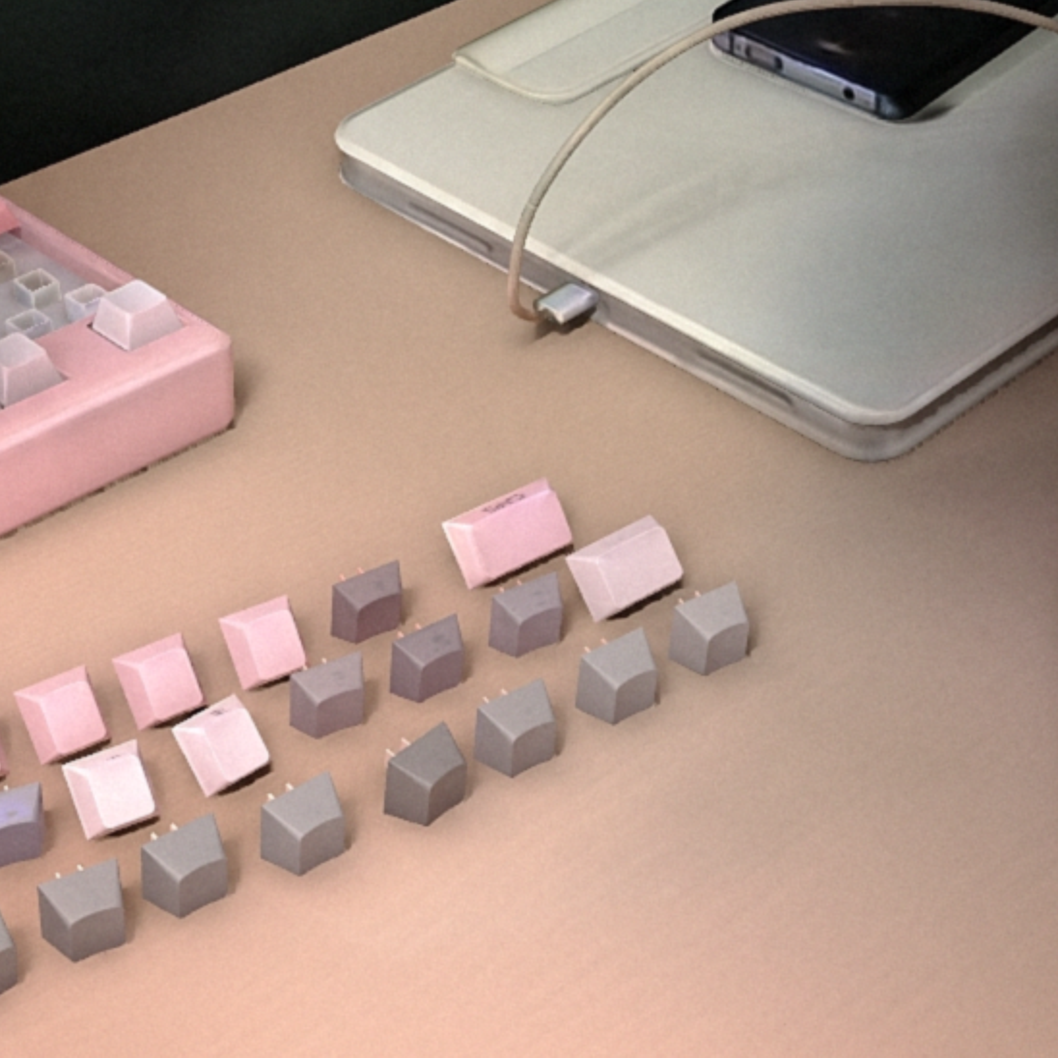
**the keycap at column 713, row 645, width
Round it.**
2 centimeters

